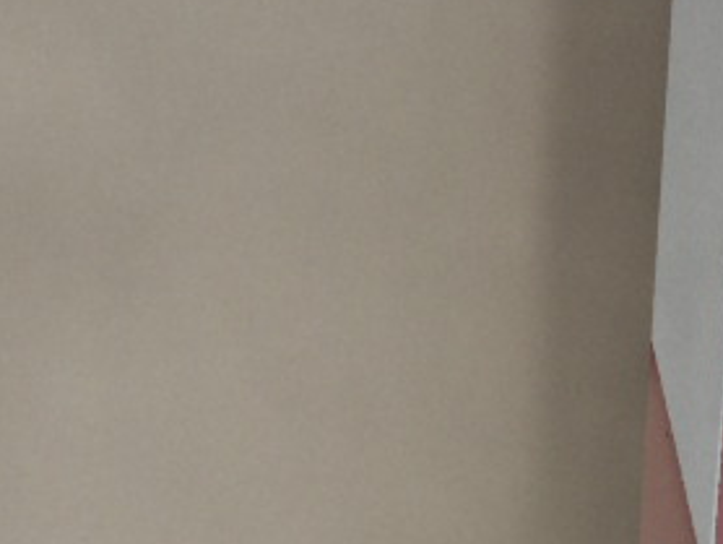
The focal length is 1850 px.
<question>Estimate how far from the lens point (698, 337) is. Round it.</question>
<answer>90 centimeters</answer>
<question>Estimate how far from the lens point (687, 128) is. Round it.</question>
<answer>94 centimeters</answer>
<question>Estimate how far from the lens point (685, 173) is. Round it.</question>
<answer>95 centimeters</answer>
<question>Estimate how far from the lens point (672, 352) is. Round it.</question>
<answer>99 centimeters</answer>
